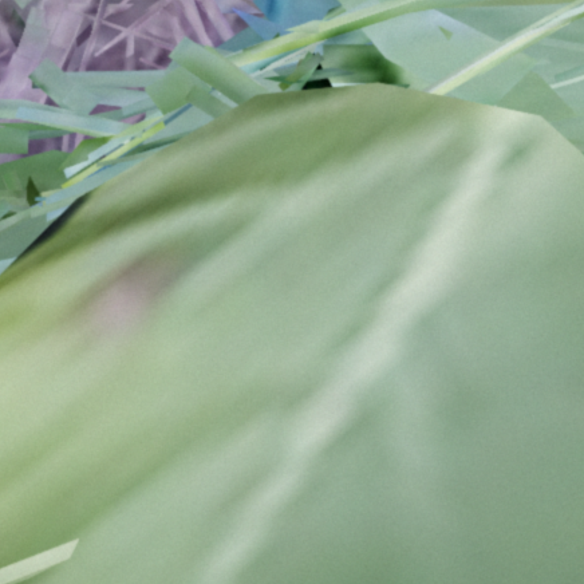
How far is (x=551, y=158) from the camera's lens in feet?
0.411

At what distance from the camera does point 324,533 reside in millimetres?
101

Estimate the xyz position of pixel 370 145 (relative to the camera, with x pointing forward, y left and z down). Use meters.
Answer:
(0.144, -0.010, -0.018)

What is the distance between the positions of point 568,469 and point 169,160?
0.302ft

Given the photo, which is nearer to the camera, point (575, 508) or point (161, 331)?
point (575, 508)

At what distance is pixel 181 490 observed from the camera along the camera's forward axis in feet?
0.381

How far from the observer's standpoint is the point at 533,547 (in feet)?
0.283

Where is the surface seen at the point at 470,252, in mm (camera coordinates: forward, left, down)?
(121, -18, -4)

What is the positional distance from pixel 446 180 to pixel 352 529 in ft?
0.160

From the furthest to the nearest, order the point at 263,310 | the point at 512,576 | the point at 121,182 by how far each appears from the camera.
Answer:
the point at 121,182 → the point at 263,310 → the point at 512,576

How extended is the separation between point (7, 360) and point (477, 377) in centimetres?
6.8

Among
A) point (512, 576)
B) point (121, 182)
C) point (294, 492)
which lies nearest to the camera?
point (512, 576)

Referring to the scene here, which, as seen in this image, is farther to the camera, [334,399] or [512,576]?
[334,399]

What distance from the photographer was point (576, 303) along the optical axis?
0.350ft

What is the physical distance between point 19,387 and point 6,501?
0.059 ft

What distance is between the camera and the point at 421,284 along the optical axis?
0.121 meters

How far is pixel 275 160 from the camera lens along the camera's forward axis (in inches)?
5.97

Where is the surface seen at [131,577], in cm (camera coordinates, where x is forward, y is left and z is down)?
(11.0, 1.5, 2.8)

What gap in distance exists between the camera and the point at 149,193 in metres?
0.162

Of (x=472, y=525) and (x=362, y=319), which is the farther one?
(x=362, y=319)

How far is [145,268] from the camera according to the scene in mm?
148

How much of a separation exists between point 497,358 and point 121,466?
4.3cm

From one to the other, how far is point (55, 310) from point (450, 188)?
5.5cm
